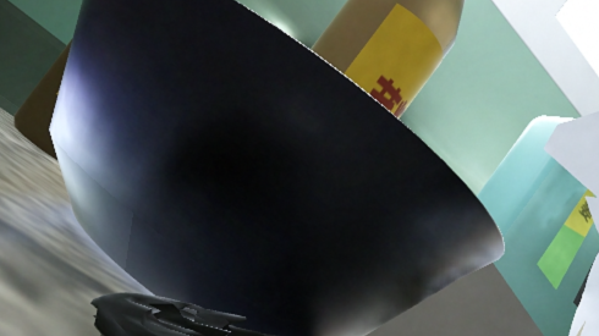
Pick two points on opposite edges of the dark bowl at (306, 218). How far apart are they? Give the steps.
Actual size ≈ 14.9 cm
Edges: (69, 50), (411, 306)
Size in pixels = √((411 − 69)² + (306 − 50)²) = 427 px
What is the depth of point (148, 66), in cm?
16.0
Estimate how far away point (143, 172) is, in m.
0.165
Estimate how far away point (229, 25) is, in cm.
14.5
